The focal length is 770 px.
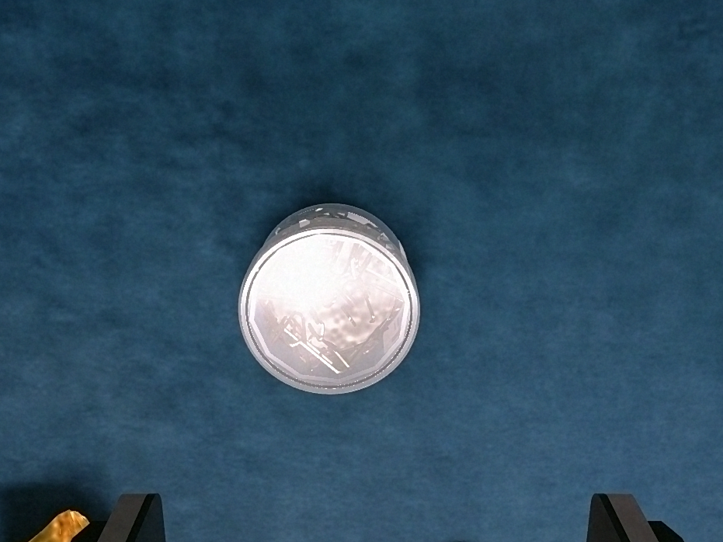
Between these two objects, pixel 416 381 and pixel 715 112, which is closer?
pixel 715 112

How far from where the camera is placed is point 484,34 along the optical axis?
25.2 cm

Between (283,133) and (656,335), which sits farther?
(656,335)

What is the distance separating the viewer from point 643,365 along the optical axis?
291 millimetres

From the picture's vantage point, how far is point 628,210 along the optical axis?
0.271m

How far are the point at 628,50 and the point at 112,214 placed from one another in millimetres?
184

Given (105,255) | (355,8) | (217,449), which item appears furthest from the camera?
(217,449)

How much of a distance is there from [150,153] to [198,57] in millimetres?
37

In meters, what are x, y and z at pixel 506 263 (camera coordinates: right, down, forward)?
(0.052, -0.003, 0.277)

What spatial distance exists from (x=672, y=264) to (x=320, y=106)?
138 mm

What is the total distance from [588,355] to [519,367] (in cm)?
2.6

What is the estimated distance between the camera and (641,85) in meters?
0.258

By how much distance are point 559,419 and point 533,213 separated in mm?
83

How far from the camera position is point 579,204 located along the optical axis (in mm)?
271

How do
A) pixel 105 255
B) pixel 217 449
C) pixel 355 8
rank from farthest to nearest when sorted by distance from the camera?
1. pixel 217 449
2. pixel 105 255
3. pixel 355 8

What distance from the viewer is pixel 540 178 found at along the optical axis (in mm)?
268

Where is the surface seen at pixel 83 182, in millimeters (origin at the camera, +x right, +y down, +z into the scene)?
(-96, -30, 267)

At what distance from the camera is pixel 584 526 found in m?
0.313

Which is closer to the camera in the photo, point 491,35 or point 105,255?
point 491,35

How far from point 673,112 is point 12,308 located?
243mm

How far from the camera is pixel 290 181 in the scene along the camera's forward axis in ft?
0.877

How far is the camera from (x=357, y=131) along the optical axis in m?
0.262

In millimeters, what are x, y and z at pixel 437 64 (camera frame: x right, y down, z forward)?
(25, -68, 255)
